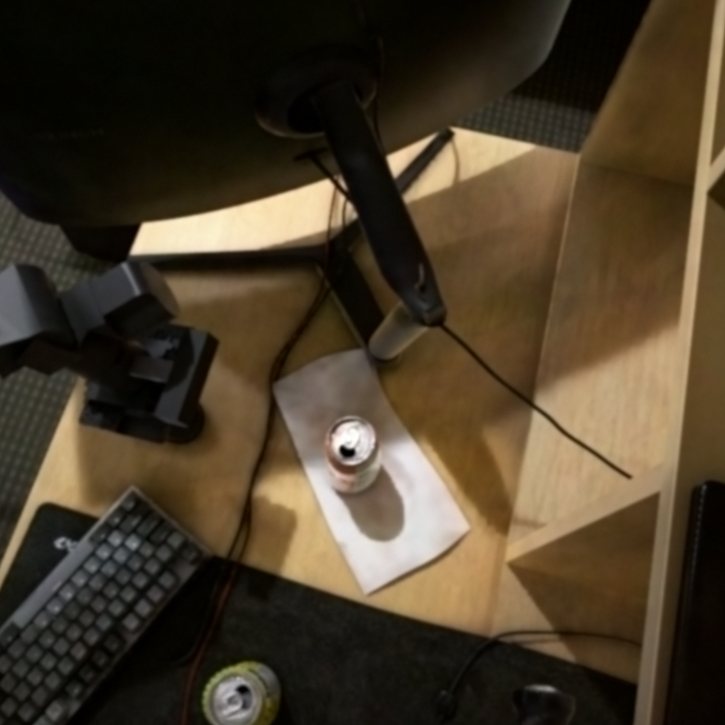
I'm trying to tell which is farther from the camera, the black cable @ (459,342) or the drink can @ (353,438).
the drink can
What's the camera depth reading for the yellow can @ (243,708)?
27.4 inches
camera to pixel (295,286) distance pls
39.0 inches
Quick one: depth of pixel (673,144)?
38.4 inches
Let me know the depth of pixel (198,491).
35.0 inches
Which of pixel (479,139) and pixel (504,446) is at the greater distance from the camera?
pixel (479,139)
How far back from the lens is pixel (404,355)?
37.6 inches
